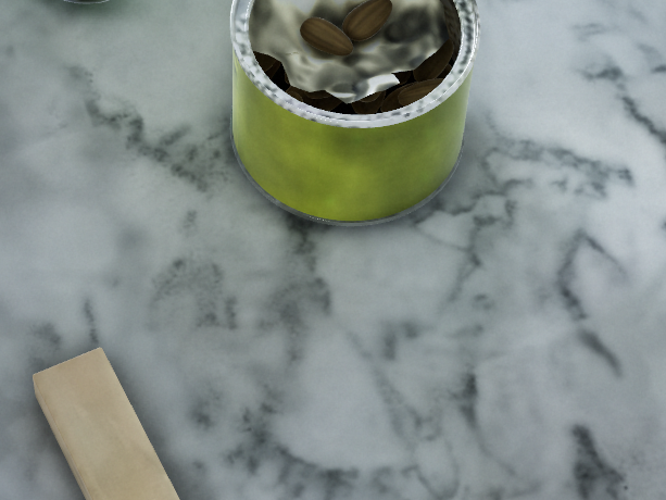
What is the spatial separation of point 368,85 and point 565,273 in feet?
0.310

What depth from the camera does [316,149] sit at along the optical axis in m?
0.732

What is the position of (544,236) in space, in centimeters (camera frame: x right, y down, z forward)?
(7.4, -0.5, 76.9)

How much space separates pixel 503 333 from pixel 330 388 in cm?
6.3

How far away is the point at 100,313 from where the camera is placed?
0.746 m

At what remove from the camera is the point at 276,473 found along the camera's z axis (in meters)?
0.716

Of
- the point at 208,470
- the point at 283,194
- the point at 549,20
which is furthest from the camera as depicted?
the point at 549,20

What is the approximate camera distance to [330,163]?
0.737m

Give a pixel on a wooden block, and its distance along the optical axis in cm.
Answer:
(76, 388), 71.3 cm

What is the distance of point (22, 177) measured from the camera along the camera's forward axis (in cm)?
77.4

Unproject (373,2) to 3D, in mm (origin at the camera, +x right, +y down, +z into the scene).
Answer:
(14, -86, 766)

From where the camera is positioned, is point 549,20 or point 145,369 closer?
point 145,369

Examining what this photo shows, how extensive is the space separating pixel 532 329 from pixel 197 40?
0.550 feet

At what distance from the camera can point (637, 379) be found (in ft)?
2.428

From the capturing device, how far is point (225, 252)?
2.495 feet

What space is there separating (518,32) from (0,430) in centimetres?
24.5

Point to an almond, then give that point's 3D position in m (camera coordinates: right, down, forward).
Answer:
(373, 20), at (0.014, -0.079, 0.762)

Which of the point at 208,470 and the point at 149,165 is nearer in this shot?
the point at 208,470

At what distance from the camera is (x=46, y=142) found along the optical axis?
0.782 m
